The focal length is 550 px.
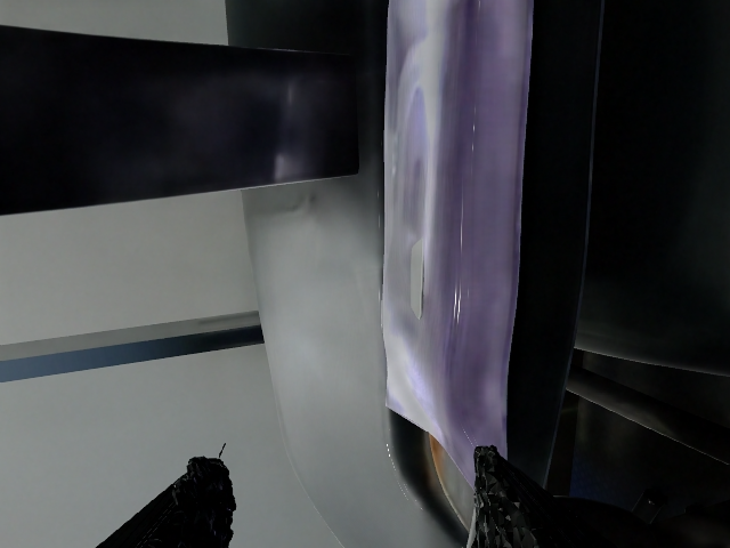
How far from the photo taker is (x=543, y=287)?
18.9 cm

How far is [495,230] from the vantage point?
6.48 inches

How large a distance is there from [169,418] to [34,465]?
0.956 feet

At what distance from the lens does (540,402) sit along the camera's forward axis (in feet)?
0.69

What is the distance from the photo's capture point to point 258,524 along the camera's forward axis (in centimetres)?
141.3

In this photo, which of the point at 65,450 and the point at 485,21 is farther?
the point at 65,450

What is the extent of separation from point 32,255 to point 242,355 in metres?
0.47

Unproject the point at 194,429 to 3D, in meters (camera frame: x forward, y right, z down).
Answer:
(1.287, -0.401, 0.366)

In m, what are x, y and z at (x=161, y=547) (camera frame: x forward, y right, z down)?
(0.065, -0.024, 0.033)

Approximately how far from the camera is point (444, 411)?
19.2 cm

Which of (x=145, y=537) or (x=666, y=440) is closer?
(x=145, y=537)

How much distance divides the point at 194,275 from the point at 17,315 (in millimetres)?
345

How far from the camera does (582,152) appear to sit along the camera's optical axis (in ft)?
0.59

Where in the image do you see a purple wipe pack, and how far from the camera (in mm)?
(452, 357), 179 mm

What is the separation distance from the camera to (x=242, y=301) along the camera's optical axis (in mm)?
1220

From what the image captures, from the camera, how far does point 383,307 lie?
10.23 inches

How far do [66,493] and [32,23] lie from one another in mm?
980

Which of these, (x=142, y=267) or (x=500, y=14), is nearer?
(x=500, y=14)
